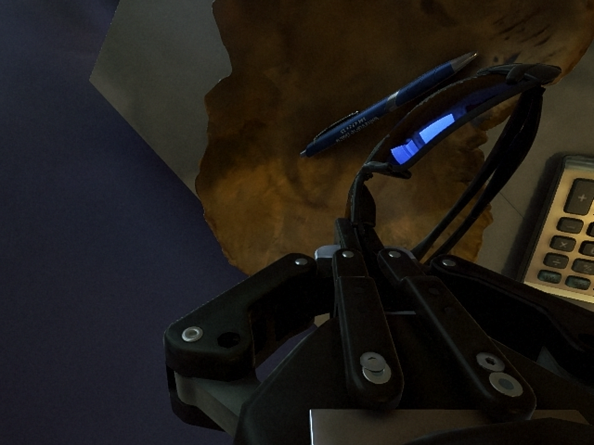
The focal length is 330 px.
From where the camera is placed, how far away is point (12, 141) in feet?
0.996

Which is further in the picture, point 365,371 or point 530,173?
point 530,173

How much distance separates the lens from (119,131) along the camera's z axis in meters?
0.400

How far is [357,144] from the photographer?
0.893 ft

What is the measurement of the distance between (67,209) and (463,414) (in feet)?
1.094

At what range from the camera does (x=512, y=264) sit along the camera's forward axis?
270mm

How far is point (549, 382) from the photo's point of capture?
76 millimetres

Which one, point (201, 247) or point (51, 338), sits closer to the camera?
point (51, 338)

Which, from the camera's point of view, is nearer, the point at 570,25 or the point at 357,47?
the point at 570,25

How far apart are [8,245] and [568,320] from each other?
0.329 m

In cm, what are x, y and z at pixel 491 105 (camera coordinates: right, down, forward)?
(6.8, -4.1, 11.6)

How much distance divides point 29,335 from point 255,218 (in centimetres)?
18.4

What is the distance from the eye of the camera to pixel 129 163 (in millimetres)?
377

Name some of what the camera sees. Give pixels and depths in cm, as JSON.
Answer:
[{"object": "blue pen", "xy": [342, 132], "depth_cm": 25.8}, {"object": "black sunglasses", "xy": [432, 116], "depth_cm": 13.0}]

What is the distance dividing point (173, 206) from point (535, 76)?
34.6 centimetres

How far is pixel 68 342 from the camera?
9.20 inches

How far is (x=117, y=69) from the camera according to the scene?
349mm

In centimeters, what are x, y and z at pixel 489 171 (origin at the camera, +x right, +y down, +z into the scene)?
(8.3, -2.2, 14.4)
